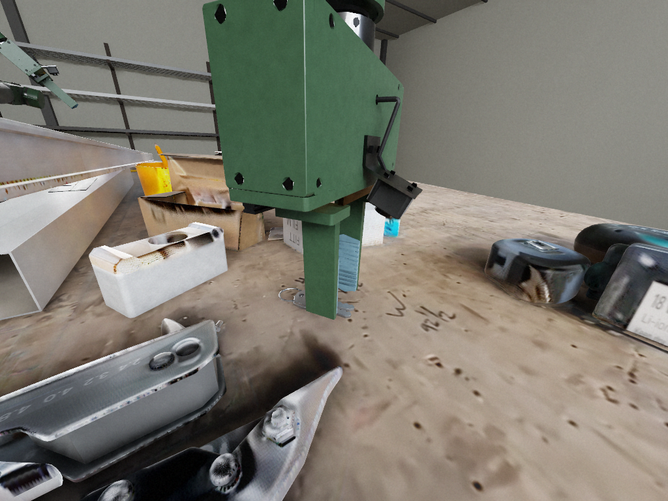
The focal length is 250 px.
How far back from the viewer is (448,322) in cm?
20.4

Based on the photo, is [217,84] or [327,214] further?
[327,214]

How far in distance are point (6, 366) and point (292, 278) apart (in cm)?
19.3

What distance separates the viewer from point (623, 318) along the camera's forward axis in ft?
0.66

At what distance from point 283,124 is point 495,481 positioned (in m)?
0.17

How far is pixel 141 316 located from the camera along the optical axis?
198 mm

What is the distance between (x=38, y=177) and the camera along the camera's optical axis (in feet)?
0.64

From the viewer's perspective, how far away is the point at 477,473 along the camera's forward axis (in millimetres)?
109

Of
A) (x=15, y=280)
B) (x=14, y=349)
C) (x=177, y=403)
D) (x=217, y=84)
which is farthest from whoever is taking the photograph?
(x=15, y=280)

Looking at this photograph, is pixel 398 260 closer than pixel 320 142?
No

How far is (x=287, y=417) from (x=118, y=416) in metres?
0.07

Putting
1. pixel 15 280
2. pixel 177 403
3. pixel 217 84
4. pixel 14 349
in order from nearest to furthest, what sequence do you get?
pixel 217 84 → pixel 177 403 → pixel 14 349 → pixel 15 280

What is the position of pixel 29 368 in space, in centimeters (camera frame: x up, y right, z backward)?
(-7.1, -18.2, -15.0)

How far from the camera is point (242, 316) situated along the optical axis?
0.20 meters

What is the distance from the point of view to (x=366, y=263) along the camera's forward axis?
30.1cm

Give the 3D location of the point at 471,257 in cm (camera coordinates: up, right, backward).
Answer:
(-0.9, 18.1, -33.0)

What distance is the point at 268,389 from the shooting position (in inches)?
5.61

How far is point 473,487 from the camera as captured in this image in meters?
0.10

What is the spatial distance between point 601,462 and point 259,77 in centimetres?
21.9

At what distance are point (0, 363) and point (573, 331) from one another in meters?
0.40

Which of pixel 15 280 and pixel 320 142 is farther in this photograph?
pixel 15 280

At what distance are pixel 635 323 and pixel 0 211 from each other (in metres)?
0.60

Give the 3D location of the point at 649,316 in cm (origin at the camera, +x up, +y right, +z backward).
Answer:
(-5.0, 23.9, -19.0)
